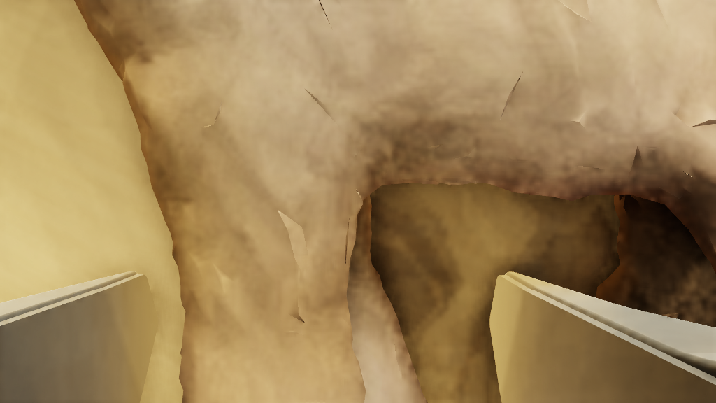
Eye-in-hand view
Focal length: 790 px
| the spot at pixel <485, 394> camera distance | 13.7cm |
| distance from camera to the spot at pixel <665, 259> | 11.3cm |
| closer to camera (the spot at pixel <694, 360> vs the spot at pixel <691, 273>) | the spot at pixel <694, 360> |
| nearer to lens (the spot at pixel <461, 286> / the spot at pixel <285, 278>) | the spot at pixel <285, 278> |
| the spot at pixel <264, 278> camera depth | 9.5cm |
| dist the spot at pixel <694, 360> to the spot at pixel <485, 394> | 8.4cm |
